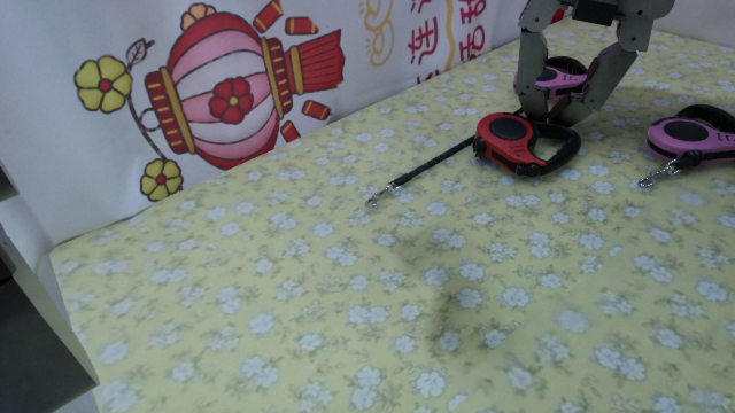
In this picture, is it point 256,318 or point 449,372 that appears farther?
point 256,318

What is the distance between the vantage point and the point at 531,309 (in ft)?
1.47

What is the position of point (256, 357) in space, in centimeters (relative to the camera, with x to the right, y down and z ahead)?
(-9.6, 13.1, 43.5)

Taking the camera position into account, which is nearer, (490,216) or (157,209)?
(490,216)

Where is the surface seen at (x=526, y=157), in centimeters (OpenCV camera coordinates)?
(18.6, -5.7, 58.5)

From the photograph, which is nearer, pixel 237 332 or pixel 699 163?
pixel 237 332

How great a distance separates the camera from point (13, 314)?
0.10 m

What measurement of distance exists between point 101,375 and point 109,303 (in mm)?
87

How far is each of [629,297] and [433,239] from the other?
0.623 feet

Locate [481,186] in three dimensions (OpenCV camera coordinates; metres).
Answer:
(0.135, -0.024, 0.592)

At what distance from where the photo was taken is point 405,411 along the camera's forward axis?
384mm

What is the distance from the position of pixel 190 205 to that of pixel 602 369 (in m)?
0.48

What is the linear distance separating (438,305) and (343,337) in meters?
0.09

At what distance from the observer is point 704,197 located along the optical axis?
540 millimetres

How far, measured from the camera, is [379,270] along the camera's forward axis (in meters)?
0.50

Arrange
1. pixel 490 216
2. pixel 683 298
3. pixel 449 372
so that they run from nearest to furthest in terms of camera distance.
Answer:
pixel 449 372 → pixel 683 298 → pixel 490 216

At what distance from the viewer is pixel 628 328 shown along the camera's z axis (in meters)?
0.42

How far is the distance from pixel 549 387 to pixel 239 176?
0.45 m

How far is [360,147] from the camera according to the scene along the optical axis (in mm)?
684

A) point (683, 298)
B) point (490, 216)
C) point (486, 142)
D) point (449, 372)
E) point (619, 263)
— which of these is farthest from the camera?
point (486, 142)

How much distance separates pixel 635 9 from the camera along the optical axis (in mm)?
540

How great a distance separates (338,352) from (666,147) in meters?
0.45

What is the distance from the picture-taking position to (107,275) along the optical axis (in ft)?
1.75
